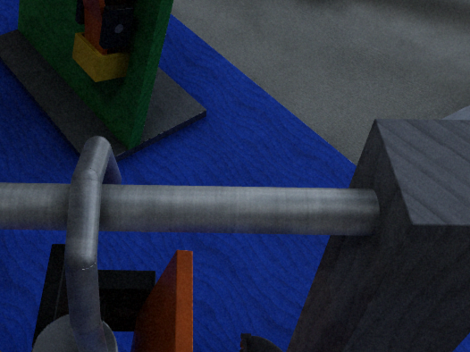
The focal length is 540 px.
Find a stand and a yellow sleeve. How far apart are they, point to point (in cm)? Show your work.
Stand: pixel (414, 233), depth ≈ 7.9 cm
Yellow sleeve: pixel (95, 61), depth ≈ 34.2 cm
Difference across the image ≈ 10.3 cm
Depth difference = 34.2 − 7.9 = 26.3 cm
Straight-line distance = √(difference across the image² + depth difference²) = √(10.3² + 26.3²) = 28.2 cm
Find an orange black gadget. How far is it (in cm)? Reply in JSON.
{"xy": [103, 6], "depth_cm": 31.9}
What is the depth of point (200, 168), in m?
0.38
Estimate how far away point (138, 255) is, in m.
0.33
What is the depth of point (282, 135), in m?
0.41
